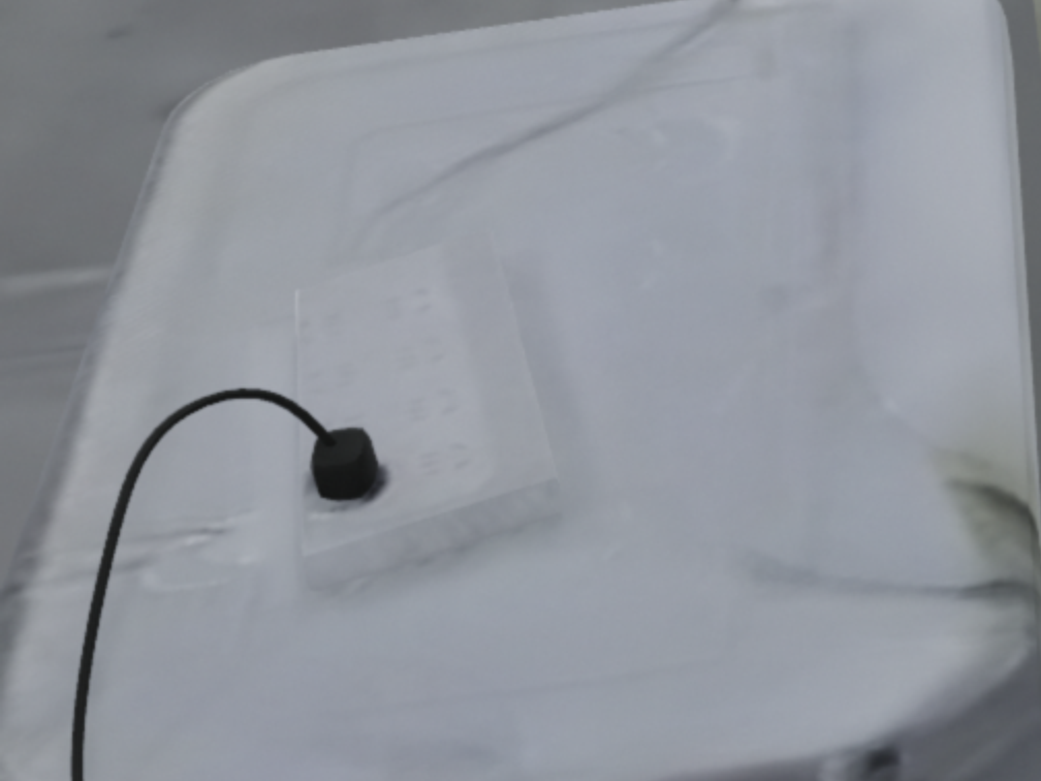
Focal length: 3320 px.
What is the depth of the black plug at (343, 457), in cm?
136.4
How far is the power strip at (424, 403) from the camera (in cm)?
138.9
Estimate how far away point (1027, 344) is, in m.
1.426
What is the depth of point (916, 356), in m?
1.404
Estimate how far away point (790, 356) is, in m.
1.420
